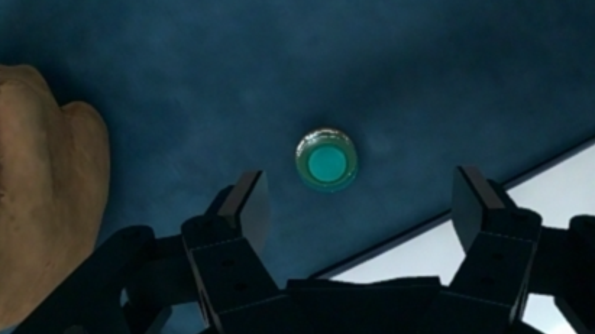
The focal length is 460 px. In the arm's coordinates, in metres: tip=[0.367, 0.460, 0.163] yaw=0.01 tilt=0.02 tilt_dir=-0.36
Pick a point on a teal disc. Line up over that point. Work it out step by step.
Teal disc: at (319, 164)
Going straight down, the gripper lands at: (355, 129)
Gap right in the picture ≈ -0.018 m
Gap up in the picture ≈ -0.013 m
Picture right, in the arm's axes = (cos(yaw), sin(yaw)) = (cos(0.01), sin(0.01)) = (1.000, 0.010)
Picture up, in the arm's axes = (-sin(yaw), cos(yaw)) = (-0.010, 1.000)
Move = gap right × picture right + gap up × picture up = -0.018 × (1.000, 0.010) + (-0.013) × (-0.010, 1.000) = (-0.018, -0.013) m
New position = tip + move = (0.367, 0.460) + (-0.018, -0.013) = (0.349, 0.447) m
Length of the move = √((-0.018)² + (-0.013)²) = 0.022 m
Lined up before moving (within 0.02 m)? 0.022 ≥ 0.02, so no
